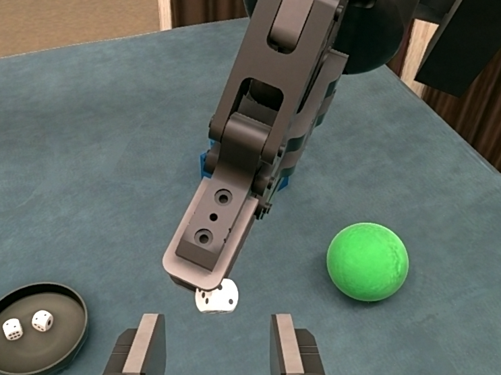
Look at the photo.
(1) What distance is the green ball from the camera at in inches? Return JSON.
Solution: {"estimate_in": 17}
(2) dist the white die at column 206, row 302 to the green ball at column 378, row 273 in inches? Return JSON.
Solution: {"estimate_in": 10}
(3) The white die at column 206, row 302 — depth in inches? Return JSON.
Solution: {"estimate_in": 8}
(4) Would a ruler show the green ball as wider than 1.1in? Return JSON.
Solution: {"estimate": true}
